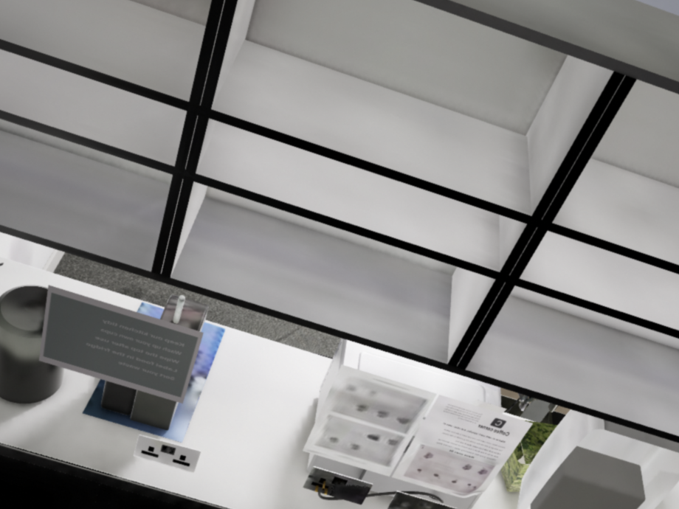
The distance from the surface at column 317, row 121 to the surface at column 266, row 39 is 0.24 meters.
Subtracting the depth of the surface at column 564, row 366 from that of the surface at column 337, row 468 gives 0.42 meters.
The camera's distance to the surface at column 10, row 34 comes out to 1.45 meters.
A string stretched from the surface at column 316, row 490 to the surface at column 564, row 366 would measure 0.63 meters.
